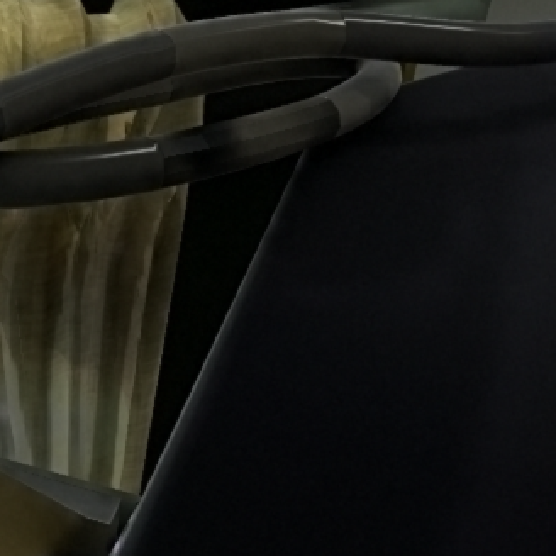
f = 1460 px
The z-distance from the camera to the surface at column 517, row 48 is 26.1 centimetres.
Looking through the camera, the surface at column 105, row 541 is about 33.6 centimetres away.
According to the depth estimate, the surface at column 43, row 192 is 19.4 centimetres from the camera.
